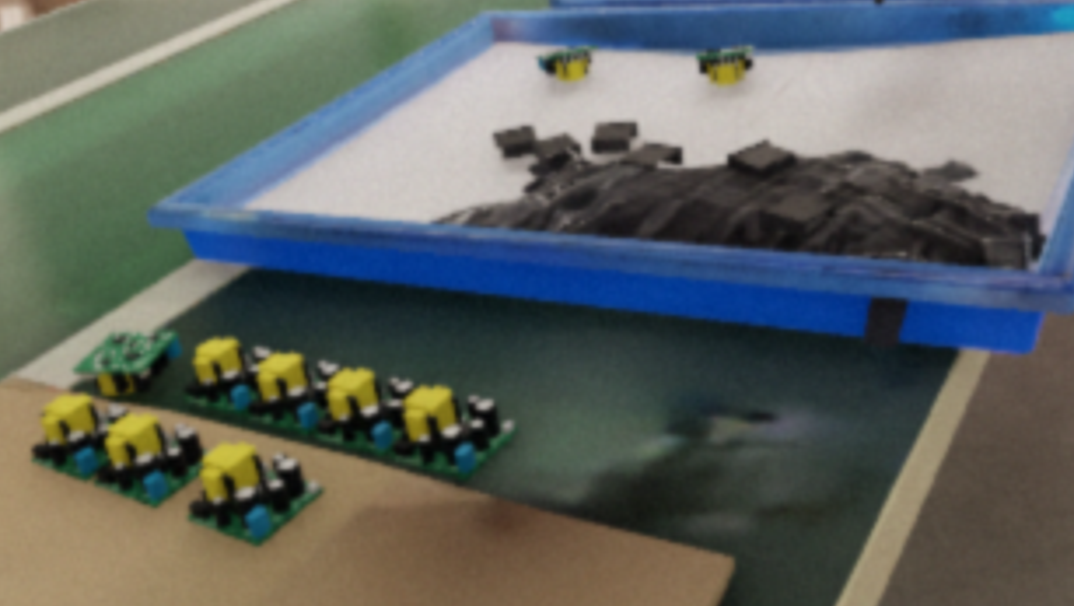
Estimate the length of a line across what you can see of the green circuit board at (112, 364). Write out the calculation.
Real size: about 3.8 cm
Edges: (76, 364), (167, 364)
Apparent size = 167 - 76 = 91 px
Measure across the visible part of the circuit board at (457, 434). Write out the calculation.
Real size: about 3.6 cm
Edges: (402, 420), (499, 446)
Apparent size = sqrt((499 - 402)^2 + (446 - 420)^2) = 100 px
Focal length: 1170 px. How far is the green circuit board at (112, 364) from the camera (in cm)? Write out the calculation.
Depth = focal length * real size / apparent size = 1170 * 3.8 / 91 = 48.9 cm
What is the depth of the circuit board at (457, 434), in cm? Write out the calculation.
Depth = focal length * real size / apparent size = 1170 * 3.6 / 100 = 42.1 cm
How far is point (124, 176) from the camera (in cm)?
79.0
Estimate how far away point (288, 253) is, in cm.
57.7
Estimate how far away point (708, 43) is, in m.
0.76
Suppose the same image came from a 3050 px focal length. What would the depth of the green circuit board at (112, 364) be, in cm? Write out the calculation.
Depth = focal length * real size / apparent size = 3050 * 3.8 / 91 = 127.4 cm
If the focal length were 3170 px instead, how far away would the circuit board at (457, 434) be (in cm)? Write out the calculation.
Depth = focal length * real size / apparent size = 3170 * 3.6 / 100 = 114.1 cm
